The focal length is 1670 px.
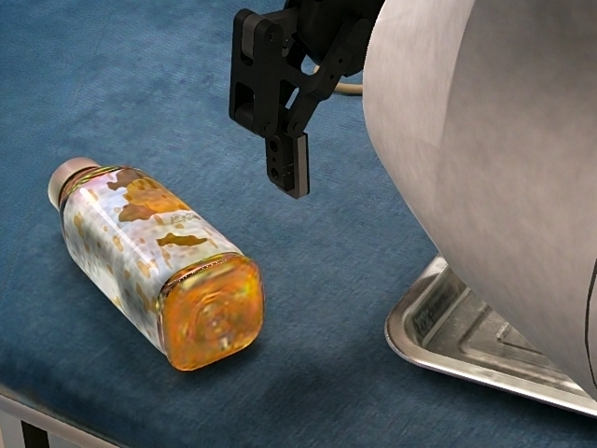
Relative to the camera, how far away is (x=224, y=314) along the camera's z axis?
35.54 inches

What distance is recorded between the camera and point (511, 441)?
84.4 cm

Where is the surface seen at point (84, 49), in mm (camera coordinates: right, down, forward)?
(-157, -128, 1224)

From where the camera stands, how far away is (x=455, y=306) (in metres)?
0.940

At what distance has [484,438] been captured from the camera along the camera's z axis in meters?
0.847

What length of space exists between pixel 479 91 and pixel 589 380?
6.7cm

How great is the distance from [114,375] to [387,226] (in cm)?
20.5

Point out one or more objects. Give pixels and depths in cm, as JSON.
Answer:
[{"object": "drink bottle", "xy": [174, 263], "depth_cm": 88.4}]

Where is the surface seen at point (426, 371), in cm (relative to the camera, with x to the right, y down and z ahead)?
(6.9, 7.9, 89.5)

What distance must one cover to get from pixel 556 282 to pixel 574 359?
0.065 ft

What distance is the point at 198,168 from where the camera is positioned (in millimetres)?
1078

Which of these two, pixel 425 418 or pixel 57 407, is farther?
pixel 57 407

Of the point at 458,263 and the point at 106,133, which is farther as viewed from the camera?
the point at 106,133

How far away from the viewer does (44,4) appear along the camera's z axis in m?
1.291

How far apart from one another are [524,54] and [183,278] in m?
0.545

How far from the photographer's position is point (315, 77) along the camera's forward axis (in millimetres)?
825

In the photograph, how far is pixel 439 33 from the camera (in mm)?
373
